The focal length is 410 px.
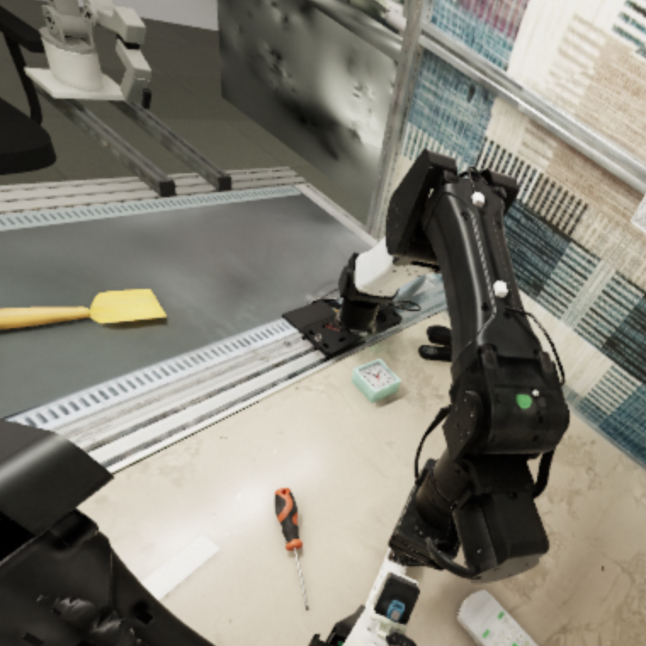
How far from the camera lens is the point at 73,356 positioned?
691 millimetres

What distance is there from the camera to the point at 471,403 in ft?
0.888

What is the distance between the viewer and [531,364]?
0.920 feet

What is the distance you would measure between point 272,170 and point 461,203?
0.973 meters

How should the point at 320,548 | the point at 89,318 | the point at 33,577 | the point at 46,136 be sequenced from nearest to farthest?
the point at 33,577 → the point at 320,548 → the point at 89,318 → the point at 46,136

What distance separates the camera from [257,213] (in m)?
1.092

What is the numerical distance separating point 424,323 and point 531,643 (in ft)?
2.082

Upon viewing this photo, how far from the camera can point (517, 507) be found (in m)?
0.256

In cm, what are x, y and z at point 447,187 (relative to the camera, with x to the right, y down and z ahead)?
(11.4, -10.7, 37.8)

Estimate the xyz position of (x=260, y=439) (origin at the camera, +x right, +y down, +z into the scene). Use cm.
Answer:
(-7.5, 17.0, 60.5)

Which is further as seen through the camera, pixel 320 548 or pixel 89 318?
pixel 89 318

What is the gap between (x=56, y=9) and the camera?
112.3 cm

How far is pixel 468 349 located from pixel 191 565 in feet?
1.267

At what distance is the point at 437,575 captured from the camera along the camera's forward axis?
1.481ft

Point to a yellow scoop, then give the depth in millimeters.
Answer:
(143, 306), 788 millimeters

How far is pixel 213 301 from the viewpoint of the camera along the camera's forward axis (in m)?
0.828

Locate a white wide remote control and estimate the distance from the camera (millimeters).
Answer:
[507, 645], 366 millimeters

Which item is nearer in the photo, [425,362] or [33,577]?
[33,577]

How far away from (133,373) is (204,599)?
1.119 ft
